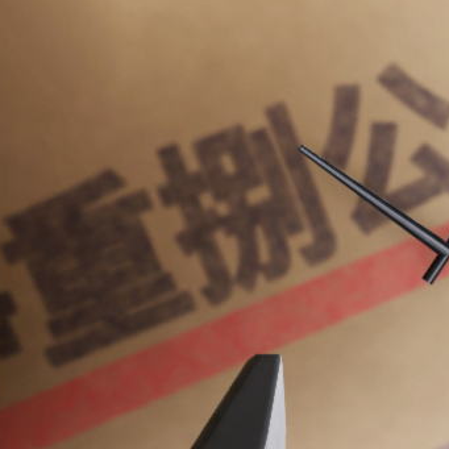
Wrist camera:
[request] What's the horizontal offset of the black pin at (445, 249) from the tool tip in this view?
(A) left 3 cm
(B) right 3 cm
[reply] B
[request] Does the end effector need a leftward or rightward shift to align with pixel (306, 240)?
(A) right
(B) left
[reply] B
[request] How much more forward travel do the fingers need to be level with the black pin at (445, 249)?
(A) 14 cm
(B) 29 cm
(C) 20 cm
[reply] C
